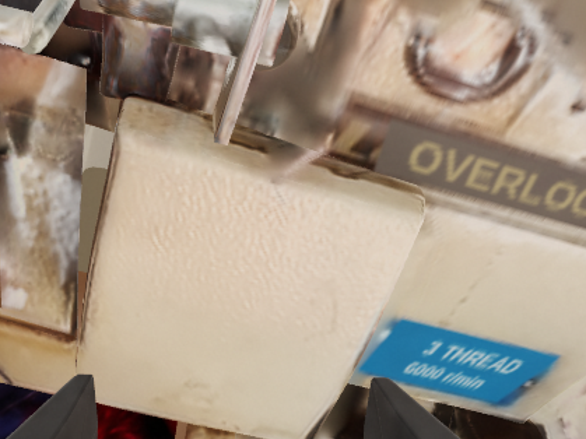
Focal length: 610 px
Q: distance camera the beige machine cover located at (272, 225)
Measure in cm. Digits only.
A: 15.2
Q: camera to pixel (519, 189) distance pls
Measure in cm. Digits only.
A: 16.9
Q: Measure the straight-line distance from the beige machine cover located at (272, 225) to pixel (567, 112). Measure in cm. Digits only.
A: 7.8
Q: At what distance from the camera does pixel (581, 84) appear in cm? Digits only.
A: 15.2
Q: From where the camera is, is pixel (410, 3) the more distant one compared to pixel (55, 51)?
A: no
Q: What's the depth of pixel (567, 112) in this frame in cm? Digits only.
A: 15.6
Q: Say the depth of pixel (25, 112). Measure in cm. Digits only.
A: 15.1
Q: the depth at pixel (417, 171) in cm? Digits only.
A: 16.5
